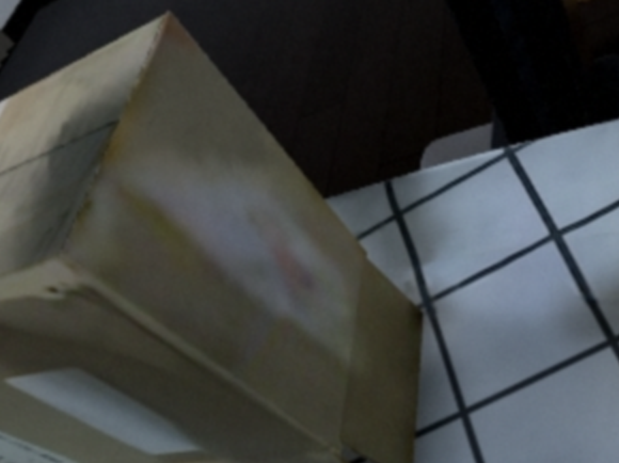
| the surface at (x=577, y=340) vs the surface at (x=161, y=233) farther | The surface at (x=577, y=340). |
| depth to the brown cardboard box at (x=191, y=374) | 22.0 centimetres. |
| the surface at (x=103, y=440) depth (from camera) | 28.1 centimetres. |
| the surface at (x=321, y=329) z-depth | 26.9 centimetres. |
| the surface at (x=101, y=237) or the surface at (x=410, y=252) in front | The surface at (x=101, y=237). |
